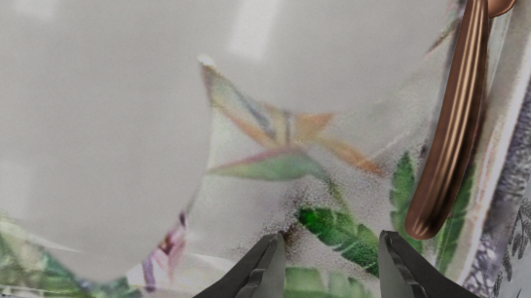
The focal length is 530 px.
- point (48, 2) sideways distance from gripper: left by 10.4 cm
- point (525, 150) left or right of hand: right
- point (48, 2) distance along gripper axis: 9.8 cm
- end effector to point (525, 150) axial: 5.4 cm
